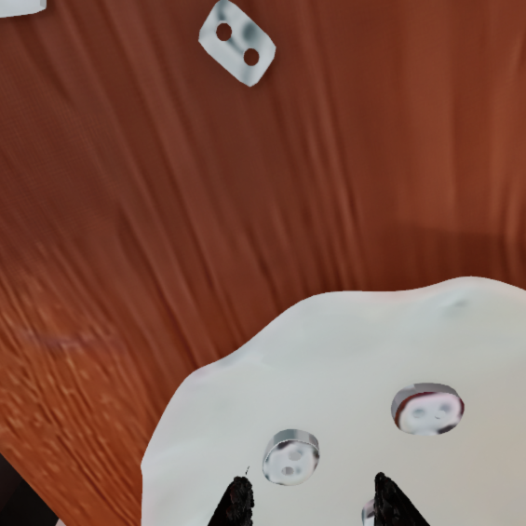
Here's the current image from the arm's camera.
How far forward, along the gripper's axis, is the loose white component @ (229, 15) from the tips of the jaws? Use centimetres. Roughly 5.0cm.
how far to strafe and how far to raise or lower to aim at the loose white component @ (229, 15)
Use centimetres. 2.1cm to the left / 11.0cm up.
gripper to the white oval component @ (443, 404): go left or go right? Right.
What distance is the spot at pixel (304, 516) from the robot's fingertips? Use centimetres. Roughly 9.2cm.
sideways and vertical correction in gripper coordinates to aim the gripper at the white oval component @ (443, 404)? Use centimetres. 5.3cm to the right / 1.0cm down.
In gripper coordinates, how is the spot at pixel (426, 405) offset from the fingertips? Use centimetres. 4.7cm to the right / 1.0cm down / 4.3cm forward.
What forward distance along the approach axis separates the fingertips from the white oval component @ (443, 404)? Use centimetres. Roughly 4.3cm.
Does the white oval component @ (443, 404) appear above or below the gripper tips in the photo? Above.
